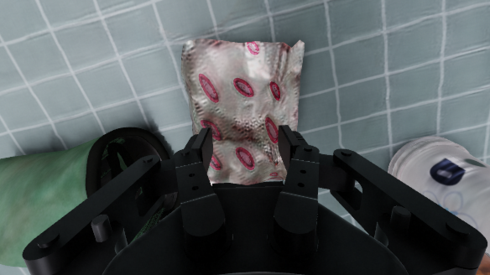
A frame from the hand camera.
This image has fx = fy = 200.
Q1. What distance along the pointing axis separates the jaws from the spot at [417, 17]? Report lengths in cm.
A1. Looks like 5.1 centimeters.

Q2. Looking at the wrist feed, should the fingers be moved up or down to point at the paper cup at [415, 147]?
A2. It has to go down to point at the paper cup at [415, 147].

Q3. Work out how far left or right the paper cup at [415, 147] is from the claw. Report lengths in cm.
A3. From here, 17.2 centimeters to the right.

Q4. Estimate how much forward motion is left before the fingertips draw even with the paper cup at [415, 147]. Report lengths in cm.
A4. Around 4.3 centimeters to go.

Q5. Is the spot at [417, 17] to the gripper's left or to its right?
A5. From what I can see, right.

